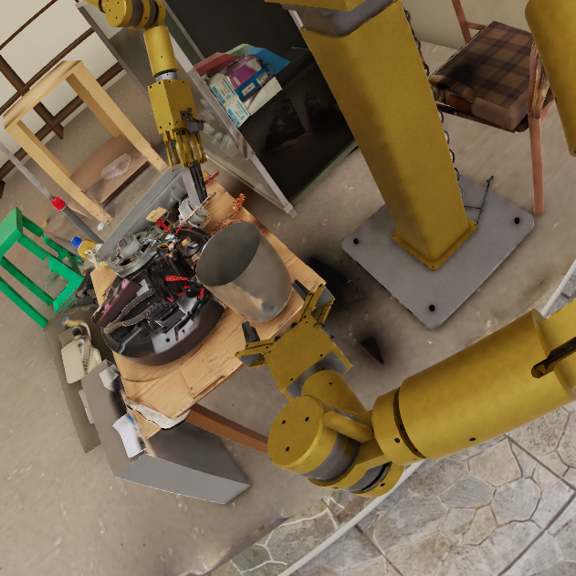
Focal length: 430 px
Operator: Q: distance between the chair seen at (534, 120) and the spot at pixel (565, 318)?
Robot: 0.821 m
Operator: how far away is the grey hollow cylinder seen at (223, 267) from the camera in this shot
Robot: 0.789 m
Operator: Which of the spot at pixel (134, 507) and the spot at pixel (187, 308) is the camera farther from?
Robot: The spot at pixel (134, 507)
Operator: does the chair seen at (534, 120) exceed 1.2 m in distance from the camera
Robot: No
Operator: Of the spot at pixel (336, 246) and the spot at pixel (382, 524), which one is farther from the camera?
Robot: The spot at pixel (336, 246)
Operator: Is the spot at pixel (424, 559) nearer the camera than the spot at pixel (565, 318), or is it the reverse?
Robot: The spot at pixel (565, 318)
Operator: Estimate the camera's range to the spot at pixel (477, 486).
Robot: 0.913 m
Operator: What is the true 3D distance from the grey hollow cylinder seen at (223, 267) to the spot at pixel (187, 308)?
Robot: 0.110 m
